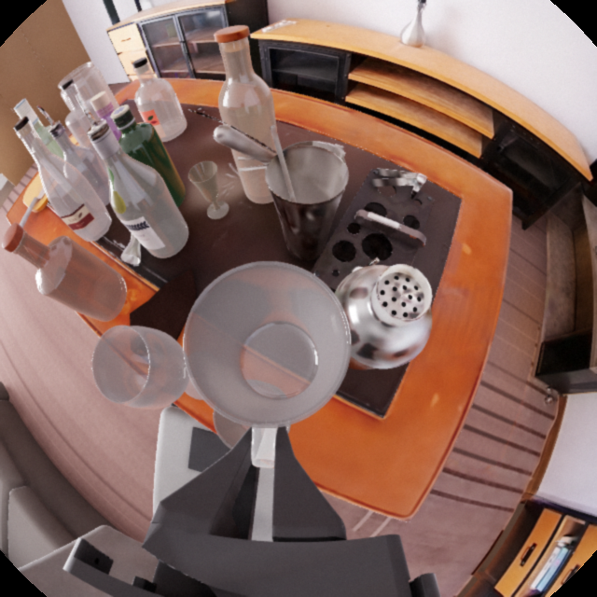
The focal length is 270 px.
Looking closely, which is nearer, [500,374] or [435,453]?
[435,453]

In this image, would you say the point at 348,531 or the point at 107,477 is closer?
the point at 348,531

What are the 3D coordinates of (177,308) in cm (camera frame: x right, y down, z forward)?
(-18.7, 1.5, 38.8)

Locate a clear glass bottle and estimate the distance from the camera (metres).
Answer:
(98, 286), 0.322 metres

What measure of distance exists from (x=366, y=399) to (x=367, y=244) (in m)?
0.243

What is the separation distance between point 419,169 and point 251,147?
375mm

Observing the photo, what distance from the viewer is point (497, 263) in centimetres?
41.8

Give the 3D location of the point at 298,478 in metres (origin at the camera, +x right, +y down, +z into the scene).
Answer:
(0.000, 0.061, 0.078)

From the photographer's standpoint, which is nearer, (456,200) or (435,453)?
(435,453)

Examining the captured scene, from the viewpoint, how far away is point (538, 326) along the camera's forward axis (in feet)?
3.294

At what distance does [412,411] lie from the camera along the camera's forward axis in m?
0.345

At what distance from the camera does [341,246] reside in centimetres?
43.6

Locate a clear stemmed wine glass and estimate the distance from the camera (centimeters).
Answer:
(144, 361), 25.8 centimeters

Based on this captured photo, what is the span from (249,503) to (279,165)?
1.059 ft

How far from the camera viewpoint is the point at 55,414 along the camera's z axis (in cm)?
90.1

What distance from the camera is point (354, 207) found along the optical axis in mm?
384

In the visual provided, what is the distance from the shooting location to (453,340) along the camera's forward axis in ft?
1.234

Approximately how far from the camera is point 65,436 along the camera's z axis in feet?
2.857

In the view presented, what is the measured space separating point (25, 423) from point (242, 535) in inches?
73.84
